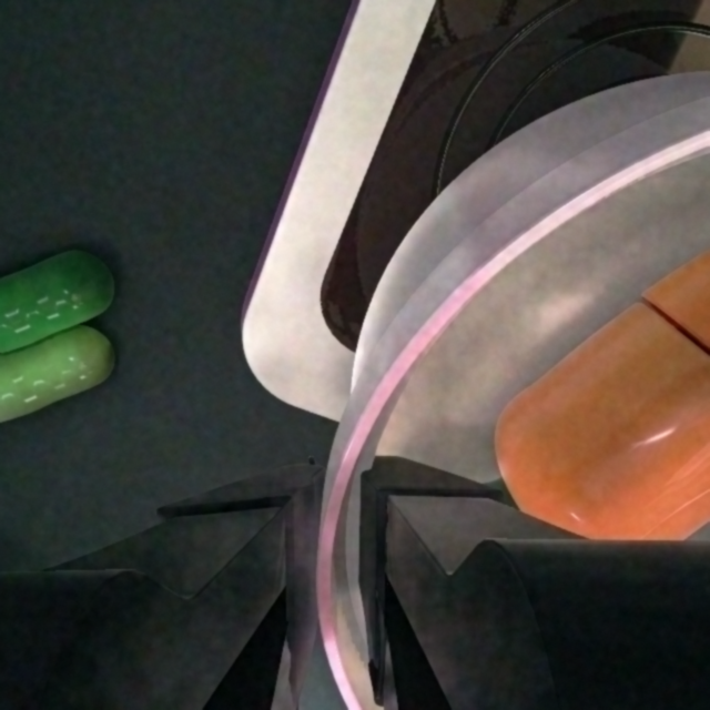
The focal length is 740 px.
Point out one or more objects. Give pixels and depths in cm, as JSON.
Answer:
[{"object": "green toy vegetable", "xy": [22, 297], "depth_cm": 19.1}]

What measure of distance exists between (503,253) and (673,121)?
20mm

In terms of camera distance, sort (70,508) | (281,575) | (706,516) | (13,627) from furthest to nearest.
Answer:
(70,508)
(706,516)
(281,575)
(13,627)

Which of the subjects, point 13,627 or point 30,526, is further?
point 30,526

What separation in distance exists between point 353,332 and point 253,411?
6.1cm

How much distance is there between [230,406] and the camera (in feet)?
0.726

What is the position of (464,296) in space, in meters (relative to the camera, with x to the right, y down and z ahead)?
(0.010, -0.006, 0.071)

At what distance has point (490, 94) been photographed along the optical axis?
15.0 centimetres

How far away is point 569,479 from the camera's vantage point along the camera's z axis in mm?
108

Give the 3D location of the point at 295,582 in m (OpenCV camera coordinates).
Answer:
(-0.007, 0.025, 0.081)

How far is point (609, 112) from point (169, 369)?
15.4 centimetres

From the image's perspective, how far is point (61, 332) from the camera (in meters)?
0.206

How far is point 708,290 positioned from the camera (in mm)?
106

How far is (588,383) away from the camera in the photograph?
11.2cm

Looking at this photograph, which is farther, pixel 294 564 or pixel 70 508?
pixel 70 508

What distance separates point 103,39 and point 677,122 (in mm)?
153

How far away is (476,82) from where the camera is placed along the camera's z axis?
14.9cm

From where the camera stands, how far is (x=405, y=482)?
0.081 metres
